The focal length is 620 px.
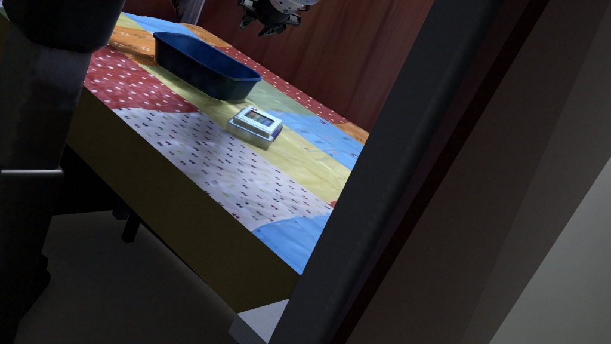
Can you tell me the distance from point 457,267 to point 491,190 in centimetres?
13.4

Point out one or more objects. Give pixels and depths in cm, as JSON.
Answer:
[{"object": "blue plastic storage tray", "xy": [188, 64], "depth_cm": 134.5}]

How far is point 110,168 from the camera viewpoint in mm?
1095

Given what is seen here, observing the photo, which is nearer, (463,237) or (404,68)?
(404,68)

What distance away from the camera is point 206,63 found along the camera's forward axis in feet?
4.912

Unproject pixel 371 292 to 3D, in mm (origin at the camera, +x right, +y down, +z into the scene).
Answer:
(66, 122, 630)

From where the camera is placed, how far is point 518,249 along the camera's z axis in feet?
3.432

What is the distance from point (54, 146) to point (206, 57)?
0.548 metres

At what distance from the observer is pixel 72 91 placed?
100.2 centimetres

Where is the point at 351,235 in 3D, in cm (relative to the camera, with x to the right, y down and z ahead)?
(4.4, 6.0, 59.3)

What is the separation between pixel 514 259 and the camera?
1.068 meters

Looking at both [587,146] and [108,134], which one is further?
[108,134]

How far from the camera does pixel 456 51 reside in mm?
524

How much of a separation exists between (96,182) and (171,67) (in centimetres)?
88.8

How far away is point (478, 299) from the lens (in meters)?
1.017

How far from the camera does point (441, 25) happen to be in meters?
0.531

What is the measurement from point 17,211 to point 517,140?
0.805 m

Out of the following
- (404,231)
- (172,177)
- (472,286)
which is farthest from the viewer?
(172,177)
